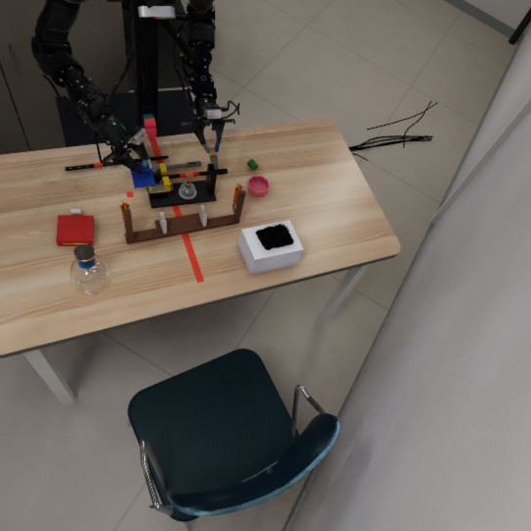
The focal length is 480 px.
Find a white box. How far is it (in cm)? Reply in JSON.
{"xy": [251, 252], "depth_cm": 133.7}
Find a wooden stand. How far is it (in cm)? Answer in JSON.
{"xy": [201, 223], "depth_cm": 142.4}
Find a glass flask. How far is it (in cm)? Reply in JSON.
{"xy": [87, 283], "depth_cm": 118.7}
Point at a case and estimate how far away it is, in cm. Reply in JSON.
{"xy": [80, 226], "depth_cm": 130.8}
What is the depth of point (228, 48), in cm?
288.2
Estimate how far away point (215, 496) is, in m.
1.100
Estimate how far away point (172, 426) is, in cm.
148.7
